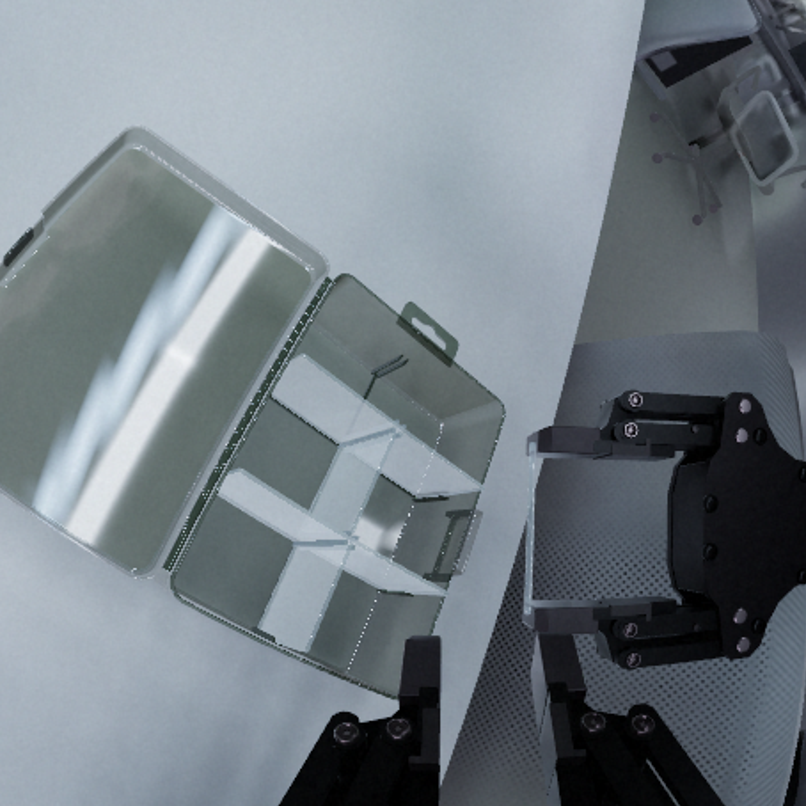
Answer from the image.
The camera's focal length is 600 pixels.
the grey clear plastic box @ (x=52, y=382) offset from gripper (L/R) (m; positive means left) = 0.161
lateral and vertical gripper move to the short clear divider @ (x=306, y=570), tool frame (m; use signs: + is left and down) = 0.071, 0.058
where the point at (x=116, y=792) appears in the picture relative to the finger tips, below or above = below
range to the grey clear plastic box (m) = 0.195
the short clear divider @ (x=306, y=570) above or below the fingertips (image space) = above
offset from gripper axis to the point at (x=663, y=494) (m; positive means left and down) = -0.137, 0.111
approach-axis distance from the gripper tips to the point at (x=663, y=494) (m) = 0.239
